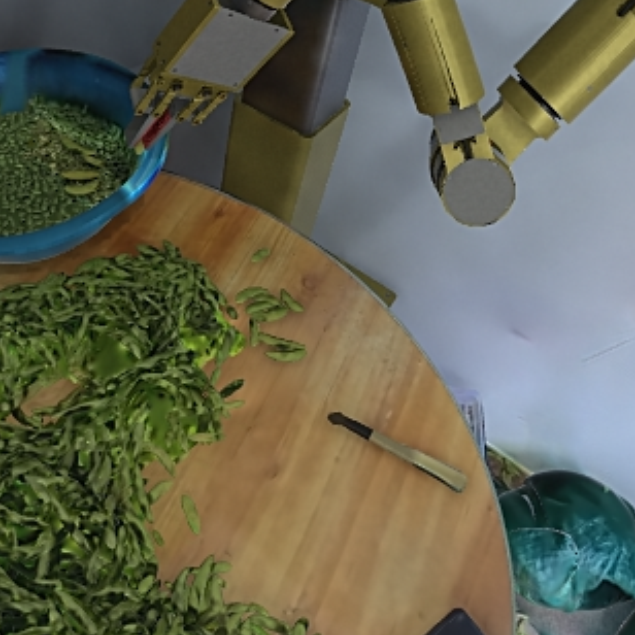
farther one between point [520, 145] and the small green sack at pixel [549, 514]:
The small green sack at pixel [549, 514]
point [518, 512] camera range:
141.9 cm
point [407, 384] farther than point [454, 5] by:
28.5 cm
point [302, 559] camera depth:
63.3 cm
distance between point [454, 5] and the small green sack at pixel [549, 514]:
121.5 cm
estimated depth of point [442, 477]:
71.7 cm
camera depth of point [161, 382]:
65.9 cm
